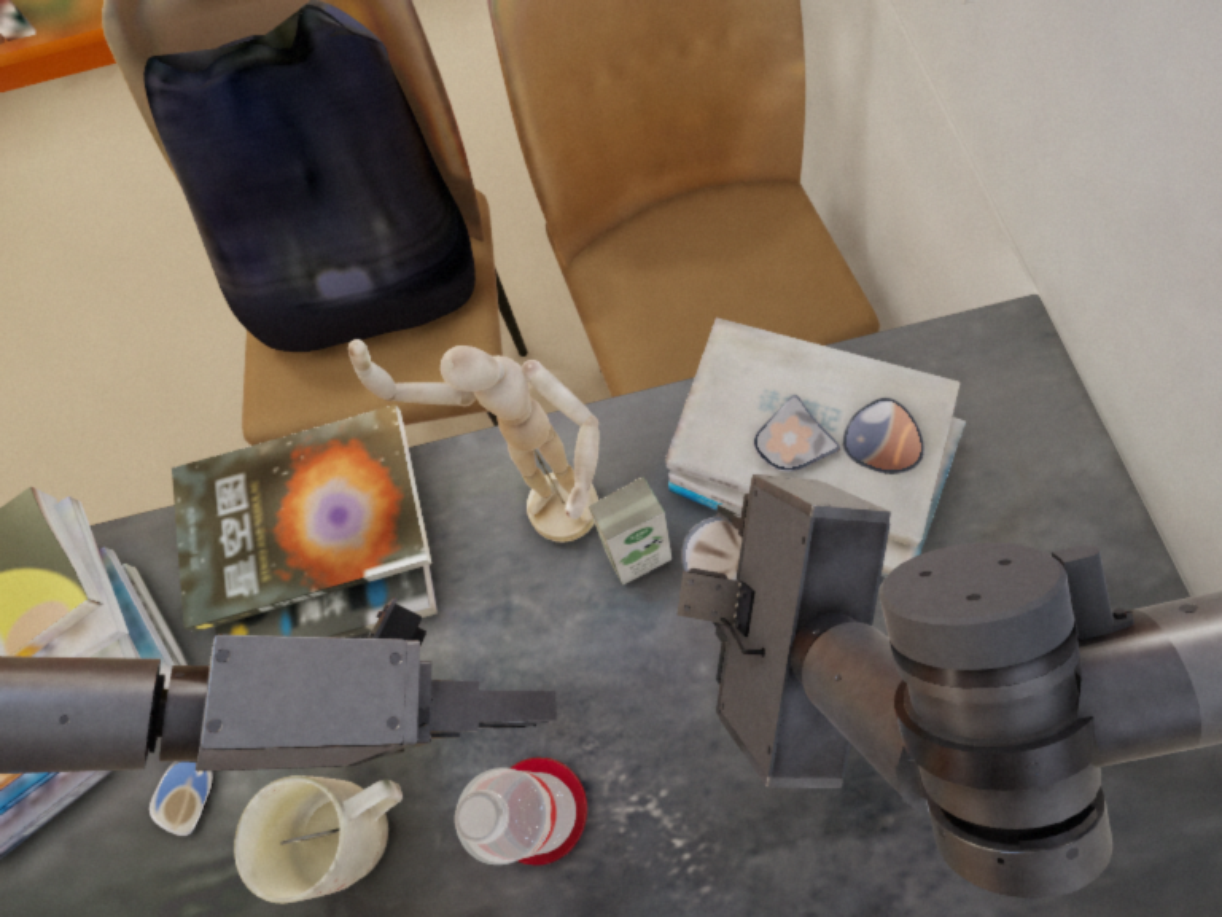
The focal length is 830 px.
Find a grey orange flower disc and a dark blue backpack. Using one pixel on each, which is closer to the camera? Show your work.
Grey orange flower disc: at (802, 432), depth ≈ 73.9 cm
Dark blue backpack: at (315, 145), depth ≈ 108.0 cm
Compare the depths: 73.9 < 108.0
Closer: grey orange flower disc
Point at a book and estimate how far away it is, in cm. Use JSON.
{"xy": [108, 621], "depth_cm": 74.6}
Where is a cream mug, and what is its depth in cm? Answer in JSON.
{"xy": [342, 855], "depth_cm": 63.2}
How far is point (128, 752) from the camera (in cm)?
35.6
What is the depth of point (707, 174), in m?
1.279
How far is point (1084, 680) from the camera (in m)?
0.257
